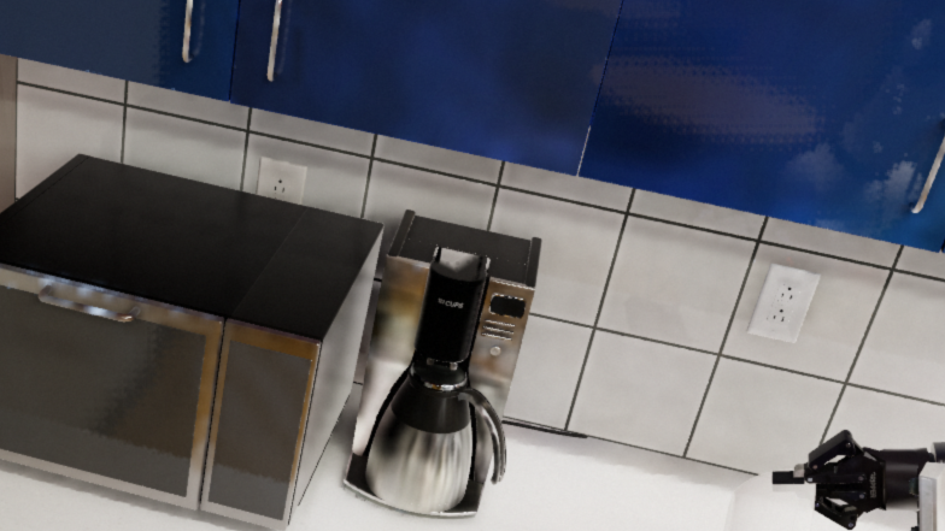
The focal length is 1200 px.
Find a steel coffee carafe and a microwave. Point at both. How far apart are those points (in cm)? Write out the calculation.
Steel coffee carafe: at (417, 481), depth ≈ 172.7 cm
Microwave: at (54, 318), depth ≈ 156.1 cm
Offset in the image plane ≈ 53.1 cm
Depth offset = 172.7 - 156.1 = 16.6 cm
Distance = √(offset in the image plane² + depth offset²) = √(53.1² + 16.6²) = 55.6 cm
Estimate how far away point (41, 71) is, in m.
1.91
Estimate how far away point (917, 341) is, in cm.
185.4
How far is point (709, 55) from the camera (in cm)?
136.1
